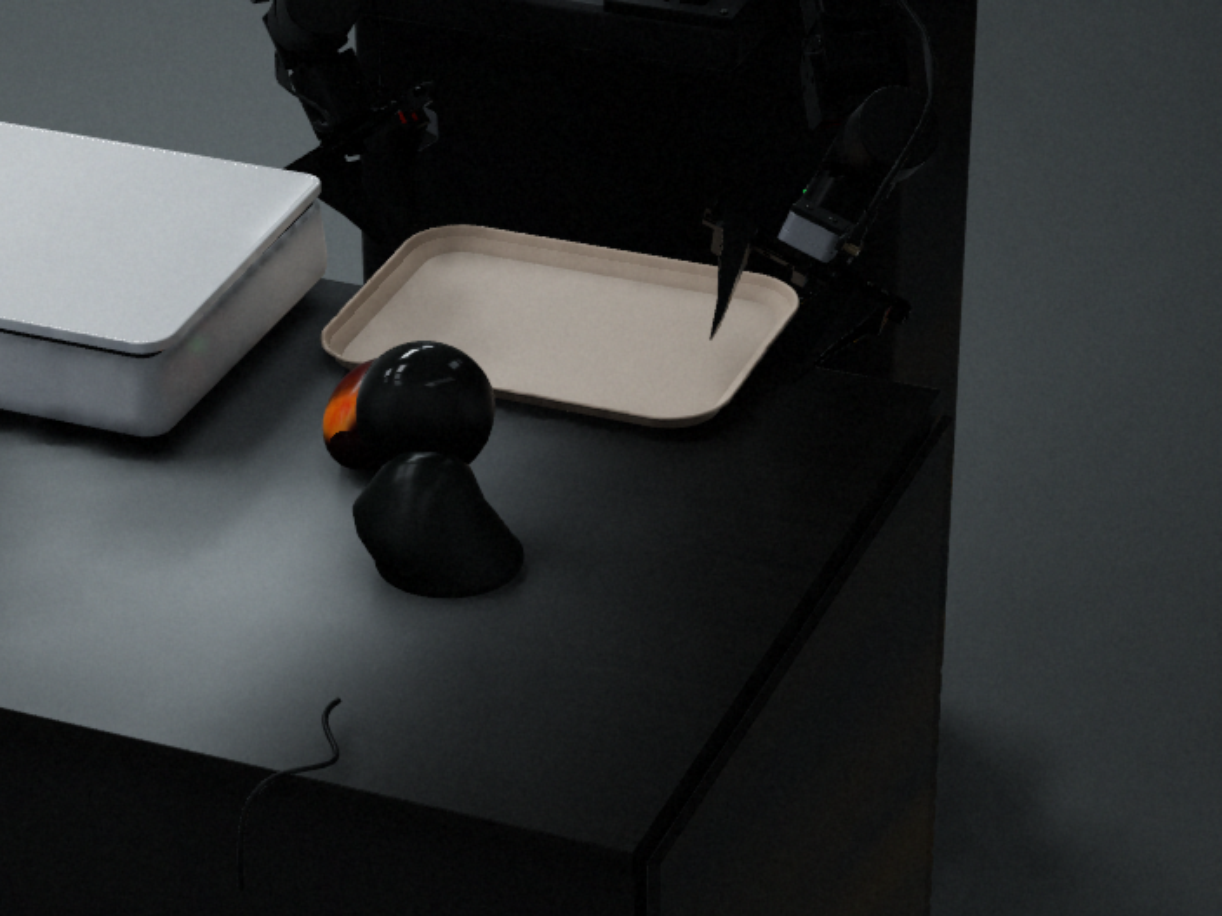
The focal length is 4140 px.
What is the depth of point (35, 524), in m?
3.024
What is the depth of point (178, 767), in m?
2.774
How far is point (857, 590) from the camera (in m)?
2.990
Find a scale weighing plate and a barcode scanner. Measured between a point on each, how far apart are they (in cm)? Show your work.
Scale weighing plate: pixel (108, 259), depth ≈ 315.6 cm
Barcode scanner: pixel (404, 508), depth ≈ 289.7 cm
Gap across the image ≈ 29.3 cm
Depth gap = 315.6 - 289.7 = 25.9 cm
Straight-line distance = sqrt(gap across the image^2 + depth gap^2) = sqrt(29.3^2 + 25.9^2) = 39.1 cm
